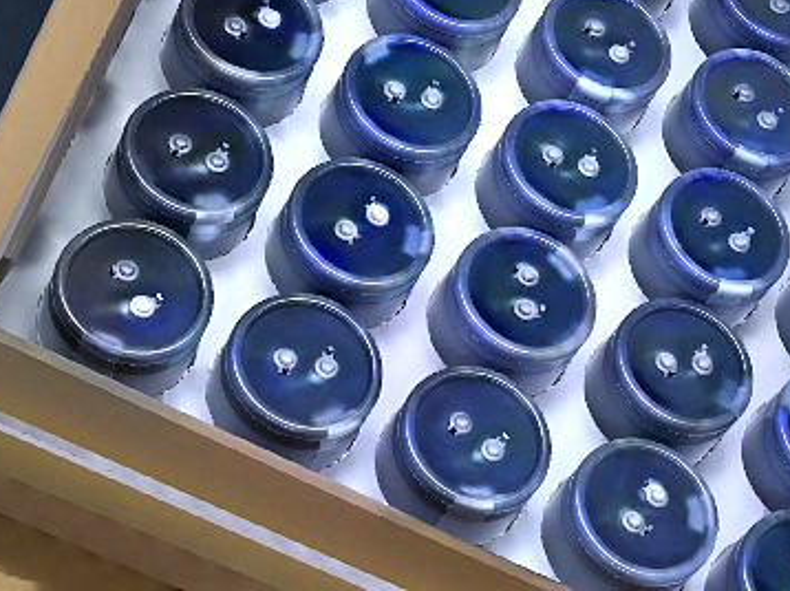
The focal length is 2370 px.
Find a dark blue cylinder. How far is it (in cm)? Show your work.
Pixel: (484, 437)
Edges: (399, 408), (531, 496)
Span in pixels = √((531 − 399)² + (496 − 408)²) = 159 px
Physical span ≈ 3.8 cm
Distance from the camera = focal length × physical span ÷ span in pixels = 2370 × 3.8 ÷ 159 = 56.6 cm
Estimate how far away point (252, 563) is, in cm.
57.9
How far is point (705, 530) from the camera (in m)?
0.572
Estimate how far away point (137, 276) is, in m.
0.557
